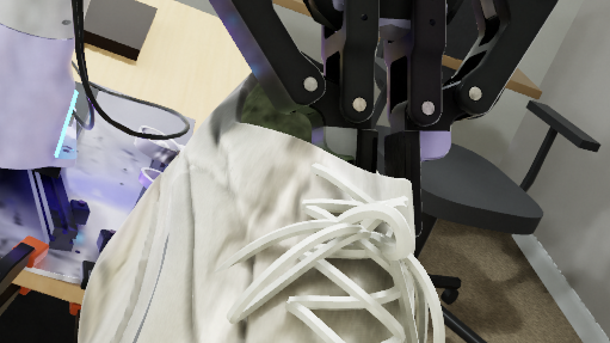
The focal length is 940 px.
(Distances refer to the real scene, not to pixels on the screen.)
How distant is point (x=54, y=135) from point (x=485, y=7)? The distance is about 69.6 cm.
What's the camera depth reading for point (x=62, y=146)? Its depth is about 102.5 cm.
From where this photo was taken, how far away is point (x=238, y=293)? 26.5 cm or so.
